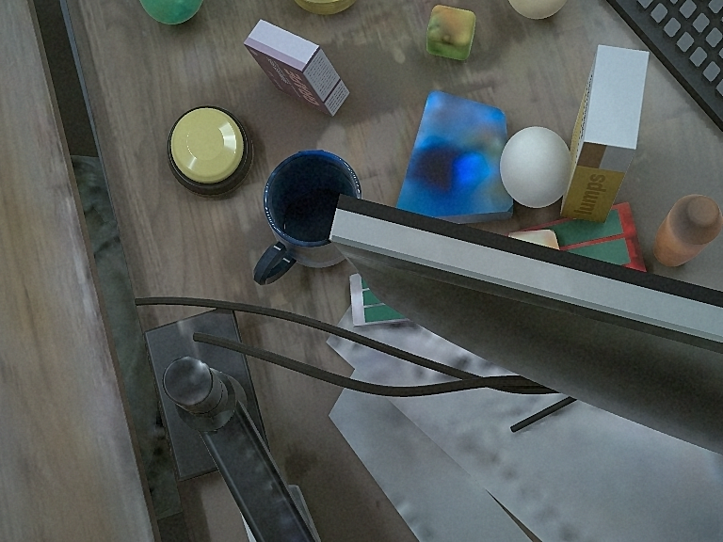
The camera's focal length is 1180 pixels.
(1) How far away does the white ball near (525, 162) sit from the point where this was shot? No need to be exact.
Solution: Around 0.99 m
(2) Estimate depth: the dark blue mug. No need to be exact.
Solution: Around 1.06 m
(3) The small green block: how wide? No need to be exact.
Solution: Around 0.04 m
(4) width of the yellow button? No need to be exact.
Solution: Around 0.08 m
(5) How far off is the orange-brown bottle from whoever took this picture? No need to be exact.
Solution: Around 0.92 m
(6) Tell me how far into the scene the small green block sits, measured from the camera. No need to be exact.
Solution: Around 1.05 m
